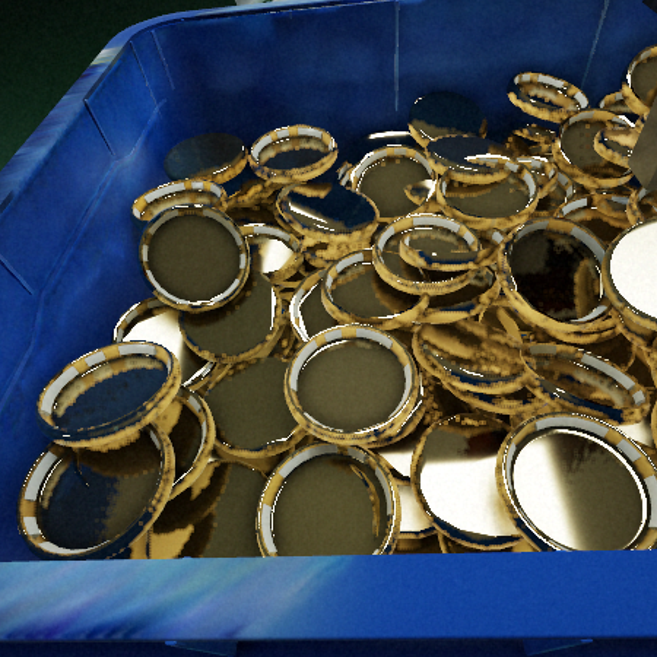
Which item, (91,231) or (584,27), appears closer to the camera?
(91,231)

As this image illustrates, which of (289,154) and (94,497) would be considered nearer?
(94,497)

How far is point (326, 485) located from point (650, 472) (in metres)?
0.140

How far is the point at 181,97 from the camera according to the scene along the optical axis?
15.43 inches

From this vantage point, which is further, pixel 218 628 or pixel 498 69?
pixel 498 69

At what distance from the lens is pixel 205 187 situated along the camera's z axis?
0.334 metres

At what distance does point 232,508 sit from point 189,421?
0.050 meters

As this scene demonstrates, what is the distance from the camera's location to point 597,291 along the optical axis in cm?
24.6

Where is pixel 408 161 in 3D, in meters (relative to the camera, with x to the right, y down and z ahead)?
(0.061, -0.128, 0.341)

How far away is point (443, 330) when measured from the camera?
0.839 feet

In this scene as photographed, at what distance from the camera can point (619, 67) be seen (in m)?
0.370

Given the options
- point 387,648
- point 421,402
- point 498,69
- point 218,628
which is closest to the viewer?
point 218,628

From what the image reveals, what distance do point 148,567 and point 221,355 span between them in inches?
7.04

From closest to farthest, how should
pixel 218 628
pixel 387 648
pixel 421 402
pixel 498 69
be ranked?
pixel 218 628, pixel 387 648, pixel 421 402, pixel 498 69

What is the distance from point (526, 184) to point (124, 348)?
27.6 cm

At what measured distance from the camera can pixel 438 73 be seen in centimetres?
37.7

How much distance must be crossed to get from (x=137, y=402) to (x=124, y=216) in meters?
0.157

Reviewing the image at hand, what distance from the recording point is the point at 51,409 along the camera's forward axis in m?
0.221

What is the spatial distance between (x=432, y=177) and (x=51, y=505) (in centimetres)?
30.2

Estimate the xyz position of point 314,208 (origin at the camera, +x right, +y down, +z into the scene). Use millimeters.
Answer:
(-9, -80, 296)

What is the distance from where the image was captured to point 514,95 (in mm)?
346

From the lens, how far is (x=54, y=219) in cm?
24.6

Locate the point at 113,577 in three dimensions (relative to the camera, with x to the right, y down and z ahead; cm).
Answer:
(-4.9, 5.7, 10.5)
